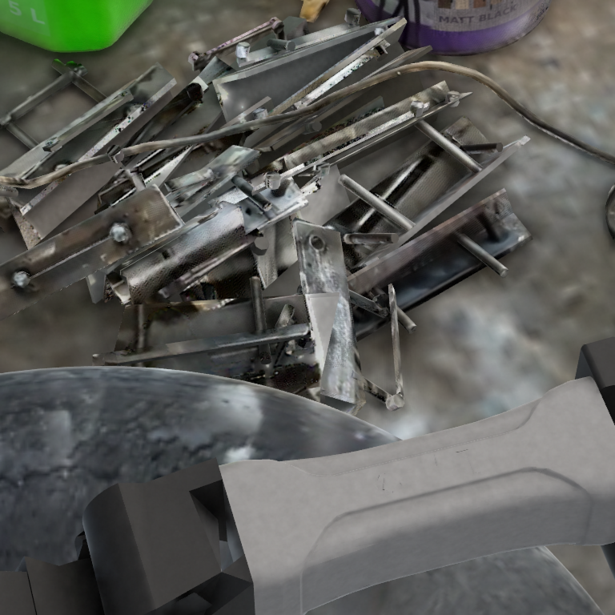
The distance separating the long thin cord @ 568,138 and the spot at 125,295 is roughly 1.2 ft.
From the viewpoint of this photo, the spot at 495,483 is 2.8 ft away.
Ranking the spot at 169,503 and the metal bracket @ 463,147 by depth, the farther comes out as the metal bracket @ 463,147.
The spot at 125,295 sits deeper in the scene than the spot at 328,535, by 1.7 ft.
